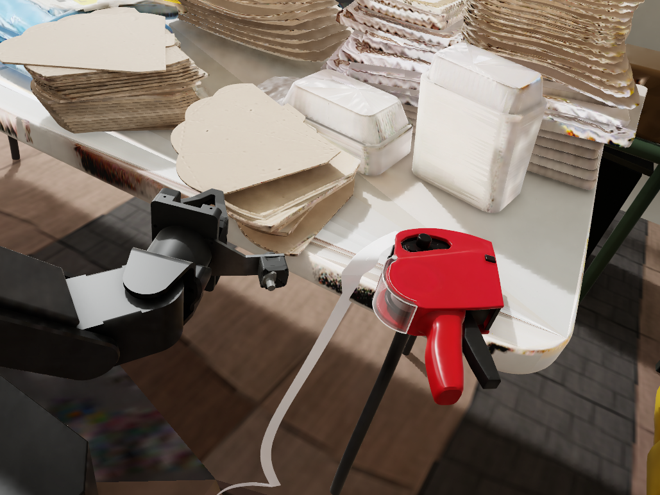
Operator: Next, the distance between the beige cardboard sheet at <249, 131> and the red pricing gun at <462, 288>.
[a] 19.3 cm
[b] 34.3 cm
Robot: b
Operator: Is the blue pack at <8, 11> nearer to the point the photo was taken from than the beige cardboard sheet at <249, 131>?
[a] No
[b] Yes
Robot: a
Operator: The spot at <449, 23> vs the red pricing gun at <462, 288>: is the first one farther from the camera?
[a] No
[b] Yes
Robot: b
Operator: For this image, determine the depth of the spot at <118, 41>.
[a] 49.8 cm
[b] 79.7 cm
[c] 127.5 cm
[d] 31.1 cm
Robot: b
Operator: Tell me by how much the spot at <475, 22> is farther from the camera than the spot at <448, 305>.
[a] 51.1 cm
[b] 24.3 cm
[c] 35.2 cm
Robot: b
